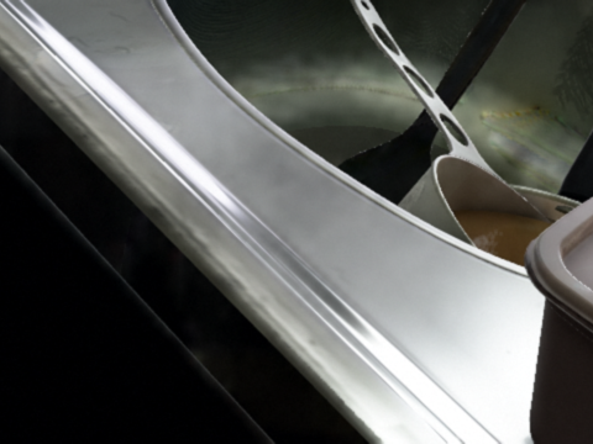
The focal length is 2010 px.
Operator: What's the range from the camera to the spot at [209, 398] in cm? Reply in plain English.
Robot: I'd estimate 81.6cm.
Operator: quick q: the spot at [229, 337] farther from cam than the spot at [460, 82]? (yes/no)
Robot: yes
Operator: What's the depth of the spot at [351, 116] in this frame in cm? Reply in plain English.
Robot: The camera is 125.1cm from the spot at [351, 116].
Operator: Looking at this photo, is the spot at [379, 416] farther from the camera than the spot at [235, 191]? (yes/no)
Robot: no
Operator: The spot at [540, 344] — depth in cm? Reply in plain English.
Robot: That's 75.2cm.
